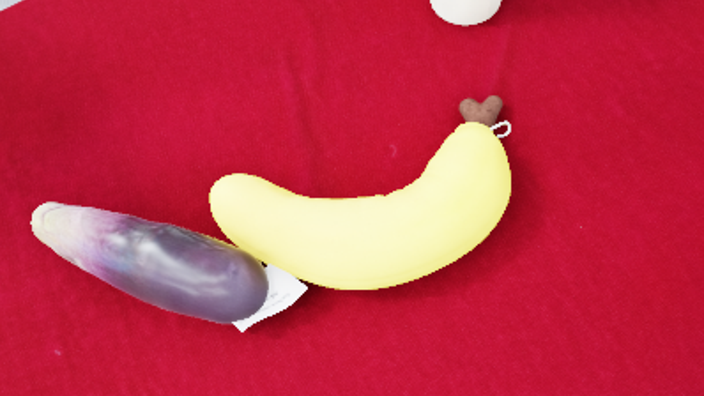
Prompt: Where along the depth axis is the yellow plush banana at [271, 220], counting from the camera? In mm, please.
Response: 334

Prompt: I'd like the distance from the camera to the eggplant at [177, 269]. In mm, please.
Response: 324

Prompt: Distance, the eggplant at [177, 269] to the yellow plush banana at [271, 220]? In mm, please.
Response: 55

